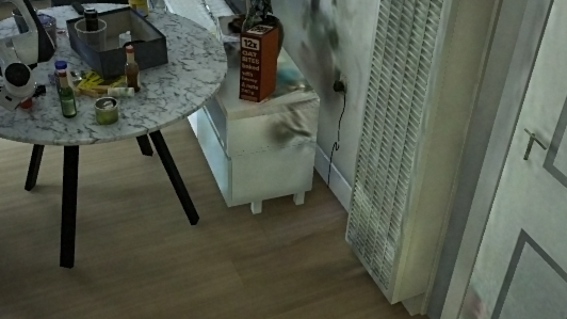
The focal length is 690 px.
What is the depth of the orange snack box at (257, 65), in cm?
277.7
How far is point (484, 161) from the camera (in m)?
2.210
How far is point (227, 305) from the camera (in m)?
2.729
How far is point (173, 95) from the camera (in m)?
2.553
